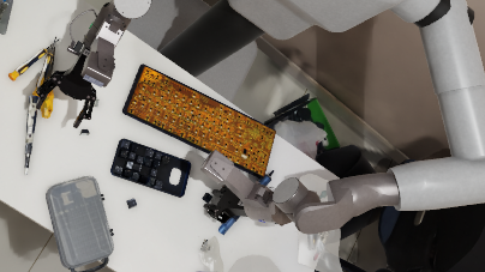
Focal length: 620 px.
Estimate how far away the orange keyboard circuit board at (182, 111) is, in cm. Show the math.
Actual span ~ 34.5 cm
Edges: (135, 89), (269, 153)
Span in pixels = sqrt((269 - 135)**2 + (153 - 89)**2) = 148 px
Depth = focal length * actual span / span in pixels = 620 * 34.5 / 148 = 144.5 cm
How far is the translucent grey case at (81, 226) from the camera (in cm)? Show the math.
Actual span ~ 18.2 cm
Edges: (70, 179), (93, 271)
Span in pixels = sqrt((93 - 70)**2 + (271 - 179)**2) = 95 px
Depth = focal length * actual span / span in pixels = 620 * 18.2 / 95 = 118.8 cm
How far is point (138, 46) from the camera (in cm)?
139.4
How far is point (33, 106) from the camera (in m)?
1.25
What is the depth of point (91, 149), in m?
1.29
